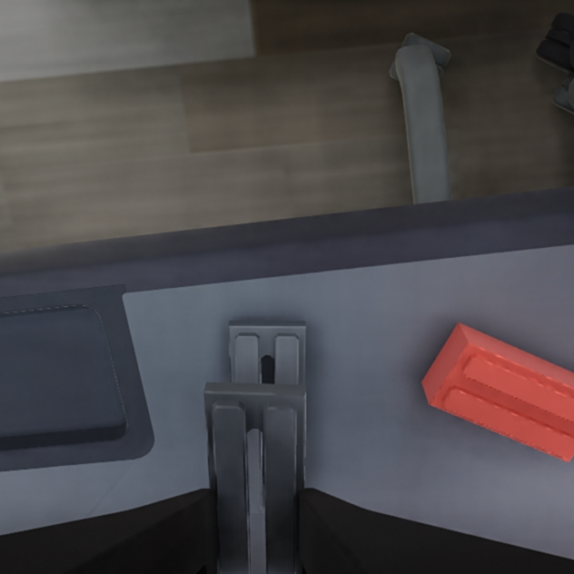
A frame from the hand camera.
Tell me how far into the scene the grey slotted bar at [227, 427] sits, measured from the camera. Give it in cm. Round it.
10
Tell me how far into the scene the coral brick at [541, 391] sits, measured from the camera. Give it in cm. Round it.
13
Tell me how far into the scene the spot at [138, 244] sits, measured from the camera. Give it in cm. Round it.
15
